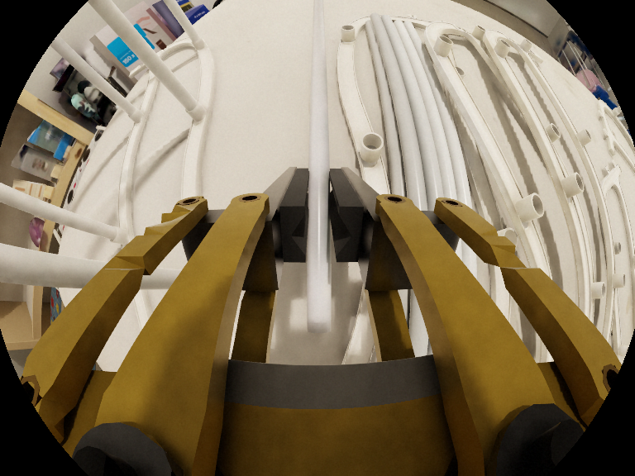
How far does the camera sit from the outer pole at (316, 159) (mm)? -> ~116 mm.
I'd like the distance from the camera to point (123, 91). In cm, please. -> ~68.6 cm.
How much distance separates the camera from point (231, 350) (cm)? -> ~13.7 cm.
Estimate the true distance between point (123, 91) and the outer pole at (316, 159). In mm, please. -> ~1352 mm.
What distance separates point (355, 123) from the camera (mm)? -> ~151 mm.
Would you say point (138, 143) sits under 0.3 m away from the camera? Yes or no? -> Yes.
